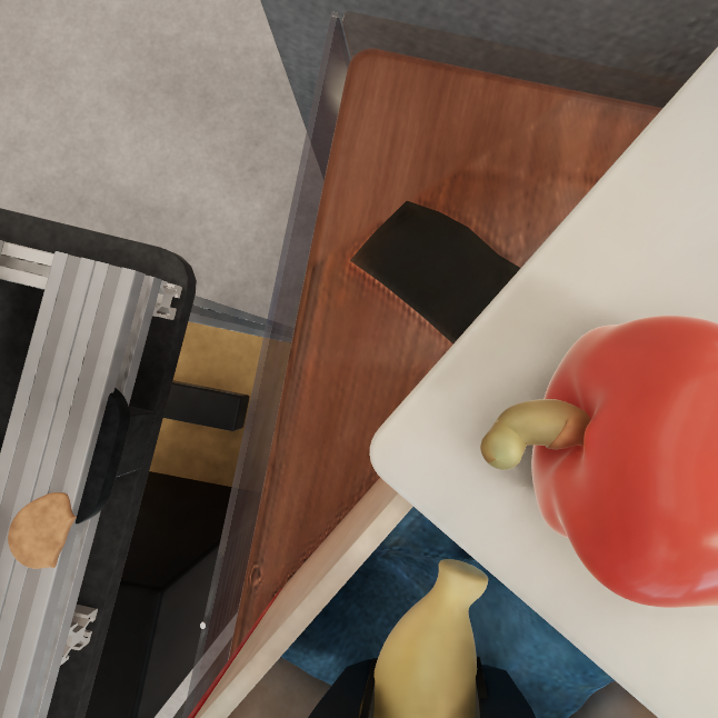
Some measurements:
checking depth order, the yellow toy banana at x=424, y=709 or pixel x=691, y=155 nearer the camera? pixel x=691, y=155
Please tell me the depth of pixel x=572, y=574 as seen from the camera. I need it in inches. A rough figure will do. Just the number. 3
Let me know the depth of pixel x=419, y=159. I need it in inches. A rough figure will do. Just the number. 8
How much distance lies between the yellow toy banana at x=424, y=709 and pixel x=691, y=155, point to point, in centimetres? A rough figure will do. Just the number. 17
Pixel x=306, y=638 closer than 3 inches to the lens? Nope
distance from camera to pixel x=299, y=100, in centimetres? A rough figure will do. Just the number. 30
